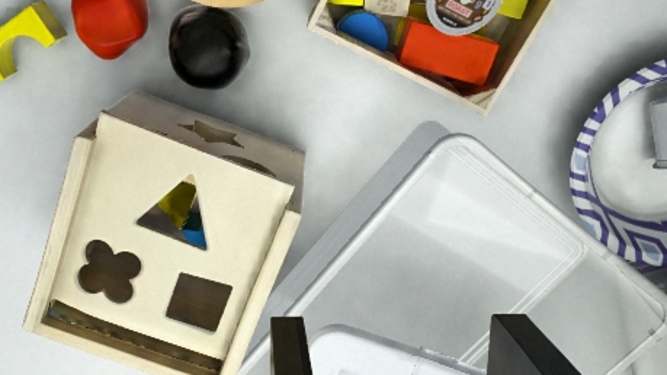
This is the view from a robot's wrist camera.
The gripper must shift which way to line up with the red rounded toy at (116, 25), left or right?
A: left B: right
A: left
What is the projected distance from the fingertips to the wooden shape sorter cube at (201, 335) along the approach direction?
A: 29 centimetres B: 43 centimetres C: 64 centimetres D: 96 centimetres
A: 29 centimetres
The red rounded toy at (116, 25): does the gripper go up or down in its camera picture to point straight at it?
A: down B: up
B: up
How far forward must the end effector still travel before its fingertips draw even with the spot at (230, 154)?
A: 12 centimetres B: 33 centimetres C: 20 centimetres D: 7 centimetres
B: 33 centimetres
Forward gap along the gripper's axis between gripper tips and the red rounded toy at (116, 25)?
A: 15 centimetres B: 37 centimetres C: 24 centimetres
B: 37 centimetres
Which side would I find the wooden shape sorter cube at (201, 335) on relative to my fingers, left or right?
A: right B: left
B: left
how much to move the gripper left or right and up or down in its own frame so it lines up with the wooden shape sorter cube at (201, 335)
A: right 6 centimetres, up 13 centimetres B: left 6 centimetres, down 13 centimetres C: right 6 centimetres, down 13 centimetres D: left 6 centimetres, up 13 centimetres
B: left 6 centimetres, down 13 centimetres
